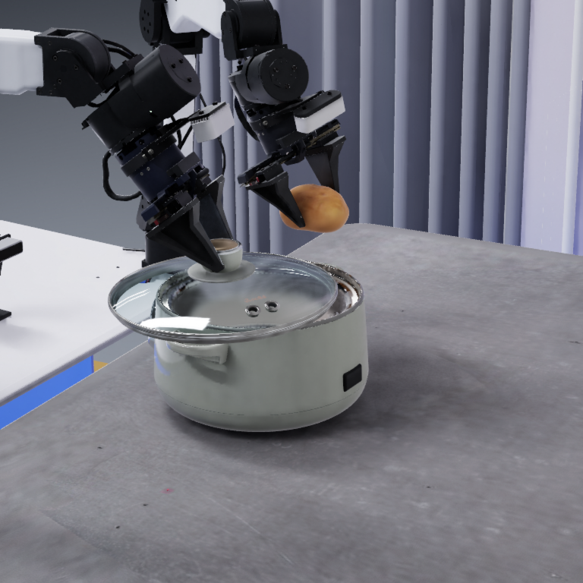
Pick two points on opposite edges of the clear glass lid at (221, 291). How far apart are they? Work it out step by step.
Physical size ≈ 23.5 cm
Edges: (110, 291), (337, 291)
Size in the image = 337 - 110 = 227 px
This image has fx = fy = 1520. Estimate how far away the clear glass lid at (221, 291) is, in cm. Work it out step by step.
Distance from the camera = focal length × physical size / size in the image = 1520 × 23.5 / 227 = 157.4 cm
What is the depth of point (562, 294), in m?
2.11
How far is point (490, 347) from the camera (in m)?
1.94
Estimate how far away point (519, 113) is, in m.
2.95
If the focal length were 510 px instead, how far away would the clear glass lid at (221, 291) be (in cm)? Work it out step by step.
Distance from the camera = focal length × physical size / size in the image = 510 × 23.5 / 227 = 52.8 cm
